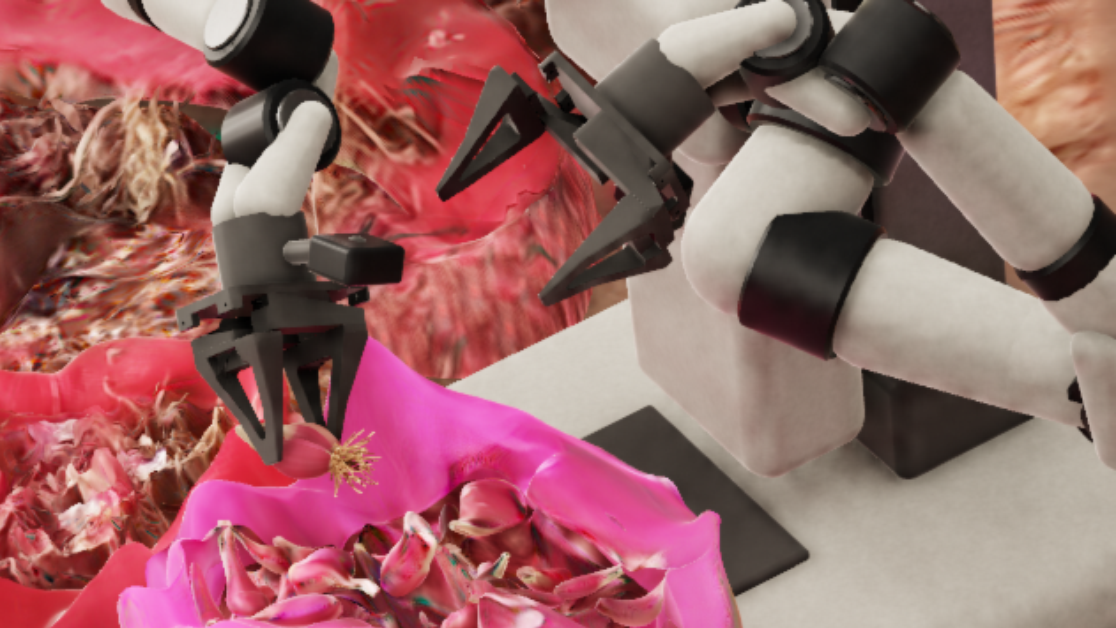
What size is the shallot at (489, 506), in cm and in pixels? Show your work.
Real size ≈ 4.3 cm
Edges: (460, 506), (527, 506)
Apparent size = 527 - 460 = 67 px
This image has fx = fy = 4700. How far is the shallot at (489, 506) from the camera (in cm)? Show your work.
Distance from the camera = focal length · real size / apparent size = 4700 · 4.3 / 67 = 301.6 cm
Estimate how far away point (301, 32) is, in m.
2.81
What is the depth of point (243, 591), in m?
2.79
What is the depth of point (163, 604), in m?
2.75
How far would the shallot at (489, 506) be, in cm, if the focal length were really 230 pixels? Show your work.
Distance from the camera = focal length · real size / apparent size = 230 · 4.3 / 67 = 14.8 cm
